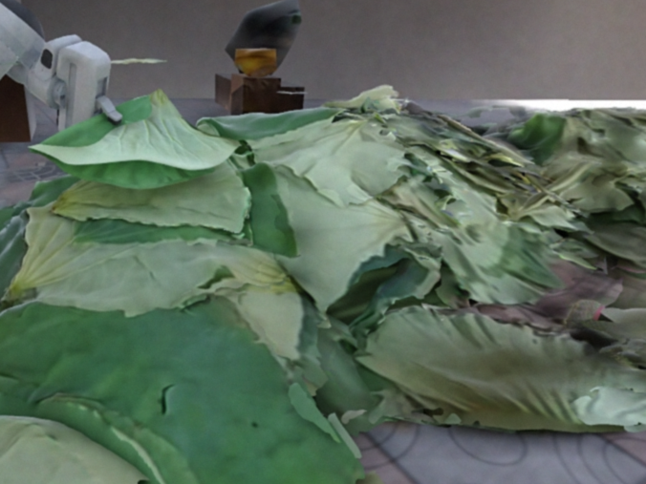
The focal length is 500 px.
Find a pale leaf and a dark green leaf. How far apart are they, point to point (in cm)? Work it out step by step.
Pale leaf: pixel (431, 370), depth: about 77.9 cm
Dark green leaf: pixel (230, 481), depth: about 49.6 cm
Offset across the image: about 29.7 cm
Depth offset = 77.9 - 49.6 = 28.3 cm
Straight-line distance = sqrt(offset across the image^2 + depth offset^2) = sqrt(29.7^2 + 28.3^2) = 41.0 cm
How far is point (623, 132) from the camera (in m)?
1.351
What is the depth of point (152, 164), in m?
0.819
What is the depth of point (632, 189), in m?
1.244
